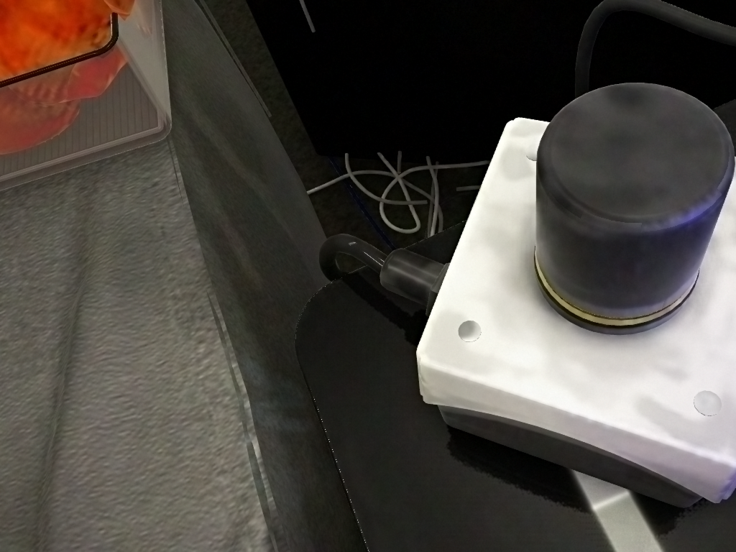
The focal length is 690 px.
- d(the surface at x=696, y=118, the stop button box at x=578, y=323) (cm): 5
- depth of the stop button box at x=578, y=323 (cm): 15
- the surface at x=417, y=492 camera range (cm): 21
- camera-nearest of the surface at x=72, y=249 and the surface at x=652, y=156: surface at x=652, y=156
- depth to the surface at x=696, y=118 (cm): 12
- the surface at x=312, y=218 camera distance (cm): 49
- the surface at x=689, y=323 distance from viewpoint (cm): 15
